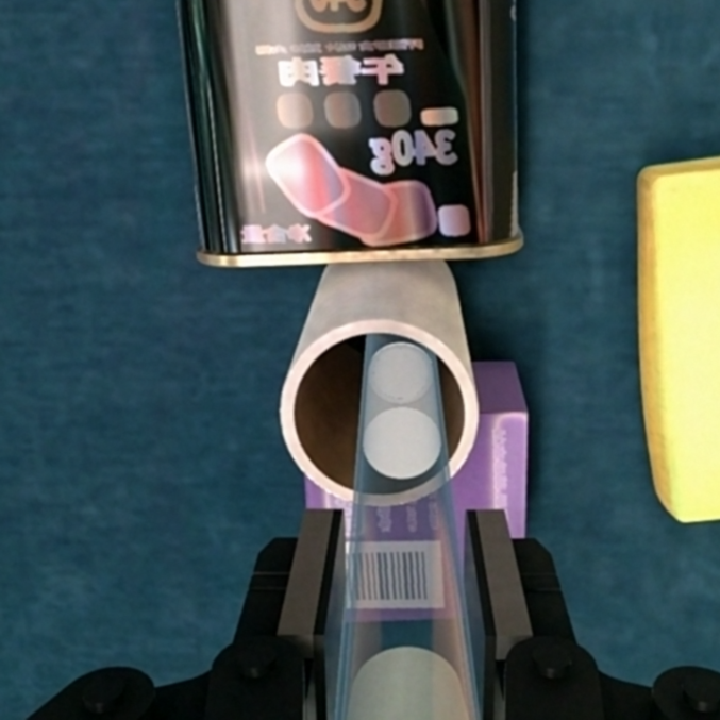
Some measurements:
[request] What's the vertical misalignment between the gripper heading and the black luncheon meat tin @ (299, 97), seen in the wrist cam?
[reply] Jog 7.1 cm up.
[request] How big is the sideways gap from the hand to the black luncheon meat tin @ (299, 97), and which way?
[reply] Should be 2.8 cm to the left.
[request] Forward gap along the tool axis between gripper tips and the black luncheon meat tin @ (299, 97)?
[reply] That'd be 11.1 cm.
